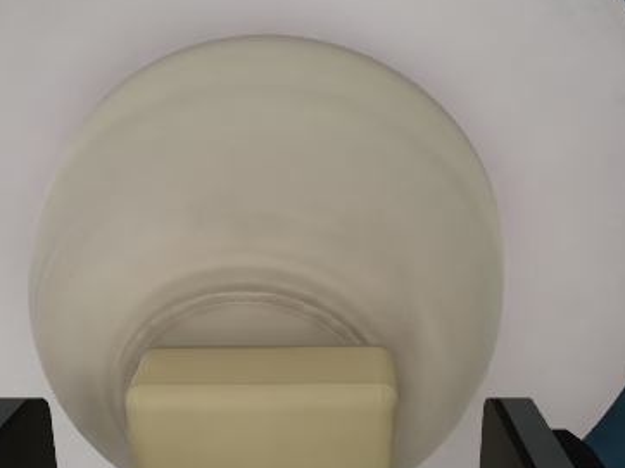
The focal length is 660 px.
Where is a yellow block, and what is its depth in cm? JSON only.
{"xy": [284, 429], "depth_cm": 10.3}
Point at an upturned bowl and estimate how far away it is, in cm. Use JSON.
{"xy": [185, 206], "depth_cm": 11.3}
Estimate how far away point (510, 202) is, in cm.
16.4
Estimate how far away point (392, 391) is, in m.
0.102
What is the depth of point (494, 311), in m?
0.137
